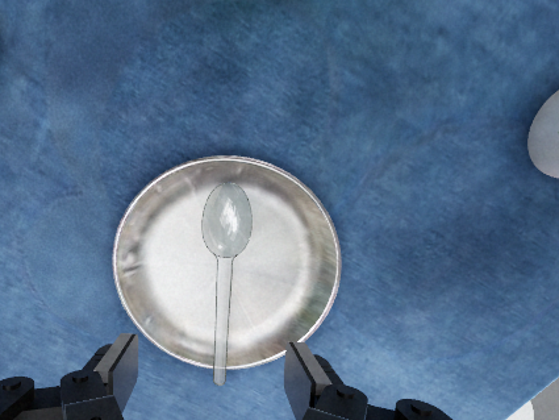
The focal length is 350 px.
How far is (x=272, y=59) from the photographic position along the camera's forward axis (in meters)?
0.207

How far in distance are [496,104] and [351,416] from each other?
196mm

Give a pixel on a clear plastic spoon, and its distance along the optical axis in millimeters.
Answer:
[226, 211], 214 millimeters

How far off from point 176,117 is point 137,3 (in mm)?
59

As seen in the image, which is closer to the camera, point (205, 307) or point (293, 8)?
point (293, 8)

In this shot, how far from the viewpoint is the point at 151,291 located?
216 millimetres

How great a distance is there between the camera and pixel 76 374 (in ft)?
0.291

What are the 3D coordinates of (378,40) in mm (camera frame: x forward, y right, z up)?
(215, 44, 84)

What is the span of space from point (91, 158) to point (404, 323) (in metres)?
0.227

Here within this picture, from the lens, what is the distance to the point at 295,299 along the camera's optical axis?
0.234 metres

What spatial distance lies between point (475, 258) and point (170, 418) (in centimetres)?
23.4

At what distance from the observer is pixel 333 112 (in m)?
0.217

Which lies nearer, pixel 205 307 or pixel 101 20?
pixel 101 20

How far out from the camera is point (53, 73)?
0.608 ft

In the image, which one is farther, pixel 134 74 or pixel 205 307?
pixel 205 307

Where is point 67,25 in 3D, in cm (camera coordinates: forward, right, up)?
(18.3, -11.6, 9.9)

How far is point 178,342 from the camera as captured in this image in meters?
0.220

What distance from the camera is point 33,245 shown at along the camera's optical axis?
0.199 metres
